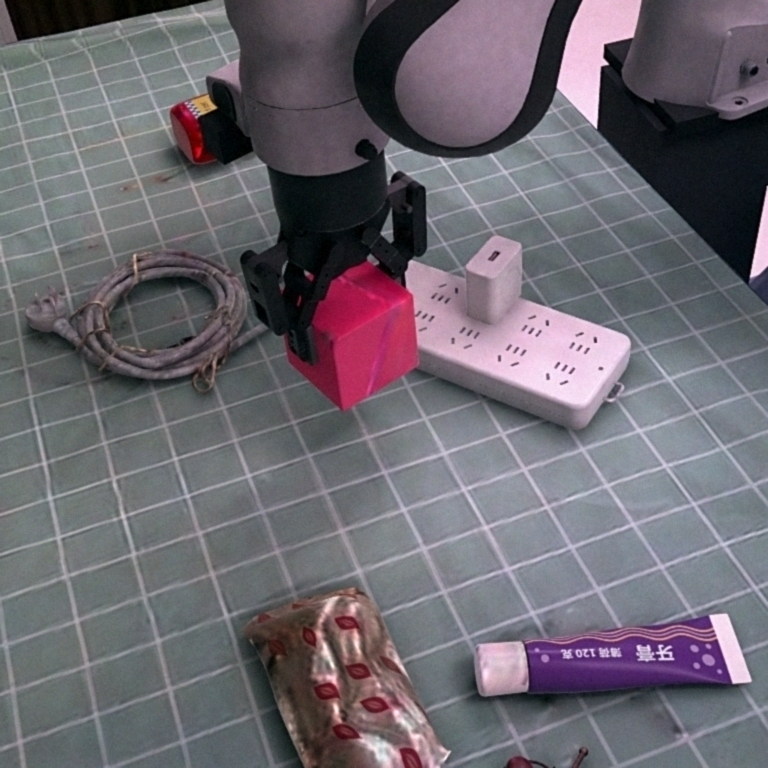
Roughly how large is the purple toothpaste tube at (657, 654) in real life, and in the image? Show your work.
Actual size: about 14.1 cm
Opposite edges: (527, 666), (739, 647)
Size in pixels = sqrt((739 - 527)^2 + (666 - 647)^2) = 213 px
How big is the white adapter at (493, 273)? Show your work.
Actual size: about 7.2 cm
Opposite edges: (493, 236), (493, 325)
Size in pixels = 325 - 236 = 89 px
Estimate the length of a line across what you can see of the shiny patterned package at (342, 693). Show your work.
Actual size: about 8.2 cm
Opposite edges: (284, 720), (402, 666)
Size in pixels = sqrt((402 - 284)^2 + (720 - 666)^2) = 130 px
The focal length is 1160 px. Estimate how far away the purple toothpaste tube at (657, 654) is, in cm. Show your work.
Distance = focal length * actual size / size in pixels = 1160 * 14.1 / 213 = 76.8 cm
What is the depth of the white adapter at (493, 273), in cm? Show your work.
Distance = focal length * actual size / size in pixels = 1160 * 7.2 / 89 = 93.8 cm
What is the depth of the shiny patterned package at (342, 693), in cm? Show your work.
Distance = focal length * actual size / size in pixels = 1160 * 8.2 / 130 = 73.2 cm
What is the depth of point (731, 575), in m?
0.789
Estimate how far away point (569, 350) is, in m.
0.913
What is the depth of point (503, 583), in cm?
79.8
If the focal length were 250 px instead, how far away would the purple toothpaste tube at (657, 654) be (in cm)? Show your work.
Distance = focal length * actual size / size in pixels = 250 * 14.1 / 213 = 16.5 cm
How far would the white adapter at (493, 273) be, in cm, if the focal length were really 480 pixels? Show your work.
Distance = focal length * actual size / size in pixels = 480 * 7.2 / 89 = 38.8 cm
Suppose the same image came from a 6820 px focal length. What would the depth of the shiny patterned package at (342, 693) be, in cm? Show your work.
Distance = focal length * actual size / size in pixels = 6820 * 8.2 / 130 = 430.2 cm
